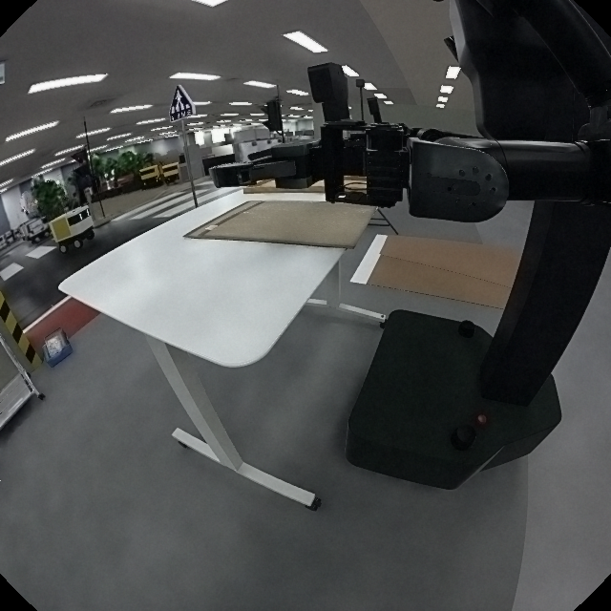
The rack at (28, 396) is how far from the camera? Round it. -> 102 cm.
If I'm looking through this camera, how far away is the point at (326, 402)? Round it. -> Close to 114 cm.
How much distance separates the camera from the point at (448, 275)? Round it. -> Close to 194 cm.
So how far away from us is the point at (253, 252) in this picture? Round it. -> It's about 50 cm away.
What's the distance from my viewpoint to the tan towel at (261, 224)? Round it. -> It's 63 cm away.
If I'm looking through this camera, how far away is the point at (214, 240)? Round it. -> It's 58 cm away.
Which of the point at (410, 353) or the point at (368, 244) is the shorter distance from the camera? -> The point at (410, 353) is nearer the lens.
